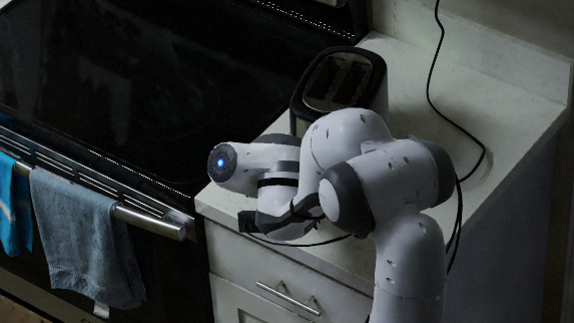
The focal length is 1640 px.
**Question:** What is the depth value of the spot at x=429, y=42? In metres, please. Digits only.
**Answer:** 3.5

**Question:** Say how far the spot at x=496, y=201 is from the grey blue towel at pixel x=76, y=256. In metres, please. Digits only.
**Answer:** 0.9

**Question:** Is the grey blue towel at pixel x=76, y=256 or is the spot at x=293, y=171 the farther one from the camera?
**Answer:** grey blue towel at pixel x=76, y=256

